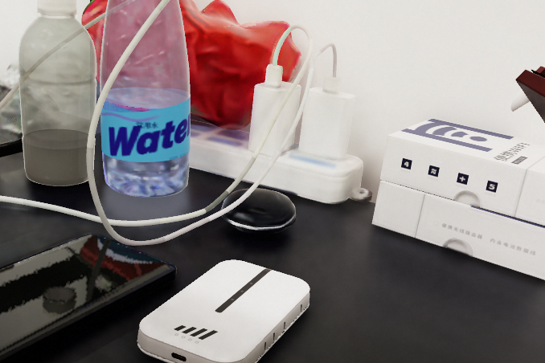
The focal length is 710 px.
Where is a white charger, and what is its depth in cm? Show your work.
Location: (323, 112)
Endpoints: (321, 156), (333, 77)
Apparent size = √((333 − 321)² + (156 − 77)²) = 80 px
True size ≈ 6.7 cm
Depth = focal length × true size ÷ apparent size = 710 × 6.7 ÷ 80 = 59.5 cm
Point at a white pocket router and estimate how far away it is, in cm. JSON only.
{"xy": [204, 333], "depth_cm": 36.0}
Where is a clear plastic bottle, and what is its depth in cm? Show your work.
Location: (66, 68)
Endpoints: (57, 18), (57, 186)
Apparent size = 186 − 18 = 168 px
True size ≈ 13.0 cm
Depth = focal length × true size ÷ apparent size = 710 × 13.0 ÷ 168 = 54.9 cm
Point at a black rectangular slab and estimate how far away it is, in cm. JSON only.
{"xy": [37, 299], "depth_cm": 39.1}
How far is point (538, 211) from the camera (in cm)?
48.2
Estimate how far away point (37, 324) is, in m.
0.367
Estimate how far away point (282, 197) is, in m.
0.528
